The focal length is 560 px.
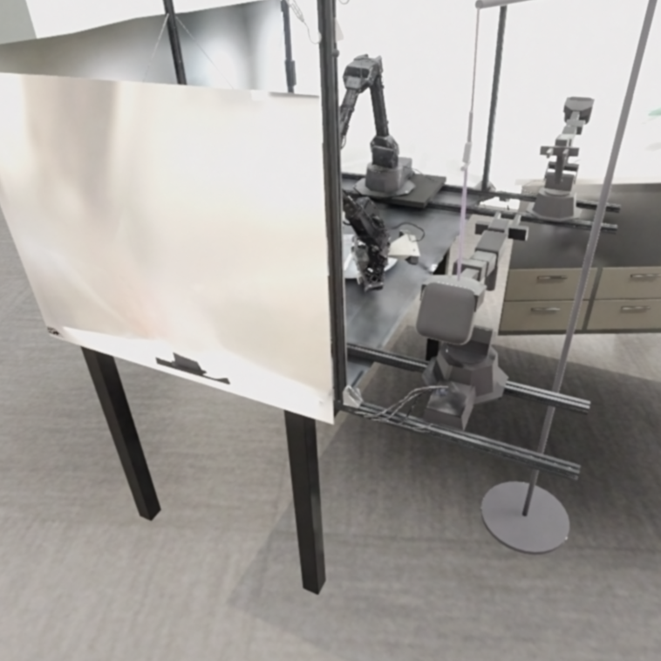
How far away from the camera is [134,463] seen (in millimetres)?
1640

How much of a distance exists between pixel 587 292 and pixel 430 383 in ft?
5.278

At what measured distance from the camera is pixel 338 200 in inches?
34.27

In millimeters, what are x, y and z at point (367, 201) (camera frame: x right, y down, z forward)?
(82, -284, 1237)

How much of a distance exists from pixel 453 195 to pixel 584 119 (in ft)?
1.530

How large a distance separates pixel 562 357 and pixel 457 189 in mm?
851

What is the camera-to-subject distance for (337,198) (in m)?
0.854

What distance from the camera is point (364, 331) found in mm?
1305

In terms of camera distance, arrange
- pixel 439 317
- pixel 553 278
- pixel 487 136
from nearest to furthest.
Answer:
pixel 439 317, pixel 487 136, pixel 553 278

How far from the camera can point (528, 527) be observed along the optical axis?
5.566ft

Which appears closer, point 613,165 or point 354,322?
point 613,165

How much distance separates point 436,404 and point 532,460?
0.185 meters

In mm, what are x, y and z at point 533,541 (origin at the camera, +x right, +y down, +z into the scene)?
(597, 620, 1657)

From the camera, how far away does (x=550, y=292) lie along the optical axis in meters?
2.413

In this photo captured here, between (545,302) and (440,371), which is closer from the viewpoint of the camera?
(440,371)

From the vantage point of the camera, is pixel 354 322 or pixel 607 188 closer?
pixel 607 188

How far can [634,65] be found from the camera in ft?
3.343

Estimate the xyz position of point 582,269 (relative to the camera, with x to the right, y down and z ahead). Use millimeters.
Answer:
(563, -135, 1255)

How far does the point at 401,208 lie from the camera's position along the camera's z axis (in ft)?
6.252

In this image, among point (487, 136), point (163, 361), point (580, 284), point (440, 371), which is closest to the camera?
point (440, 371)

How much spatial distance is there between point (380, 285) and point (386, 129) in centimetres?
72.0

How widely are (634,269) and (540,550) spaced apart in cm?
131.7

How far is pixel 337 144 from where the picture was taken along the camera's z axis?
0.826 metres
